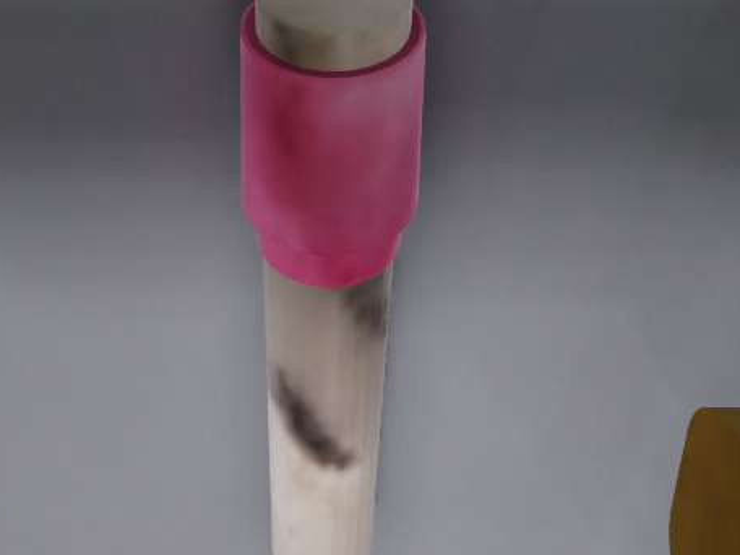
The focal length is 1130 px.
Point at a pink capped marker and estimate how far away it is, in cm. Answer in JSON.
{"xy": [339, 328], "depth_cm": 12.4}
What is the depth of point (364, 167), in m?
0.105
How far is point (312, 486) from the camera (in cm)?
14.6
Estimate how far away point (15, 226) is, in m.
0.131
